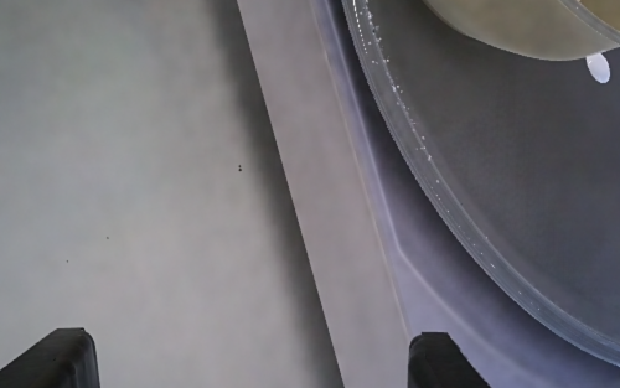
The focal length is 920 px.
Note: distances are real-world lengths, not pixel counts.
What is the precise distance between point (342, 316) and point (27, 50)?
120 mm

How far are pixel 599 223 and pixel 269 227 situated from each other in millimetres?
116

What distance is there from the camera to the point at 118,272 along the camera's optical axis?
0.866 ft

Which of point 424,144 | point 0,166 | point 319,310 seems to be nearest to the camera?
point 0,166

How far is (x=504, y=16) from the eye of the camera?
0.264m

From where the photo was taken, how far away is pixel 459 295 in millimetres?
280

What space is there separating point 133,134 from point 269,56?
0.158ft

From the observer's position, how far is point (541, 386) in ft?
0.923

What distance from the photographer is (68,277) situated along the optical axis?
25.4cm

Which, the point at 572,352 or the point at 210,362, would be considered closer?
the point at 210,362

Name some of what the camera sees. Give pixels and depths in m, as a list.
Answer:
- glass turntable plate (619, 241): 0.323 m

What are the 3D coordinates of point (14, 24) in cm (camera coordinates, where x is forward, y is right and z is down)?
(27.0, -8.5, -4.9)

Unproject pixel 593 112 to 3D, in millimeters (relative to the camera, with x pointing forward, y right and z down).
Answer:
(339, 105, -30)

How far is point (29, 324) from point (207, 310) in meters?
0.055

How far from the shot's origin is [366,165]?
0.262 metres

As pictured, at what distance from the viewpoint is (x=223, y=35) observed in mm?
316

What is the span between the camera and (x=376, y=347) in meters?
0.261

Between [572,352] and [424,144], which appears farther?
[572,352]
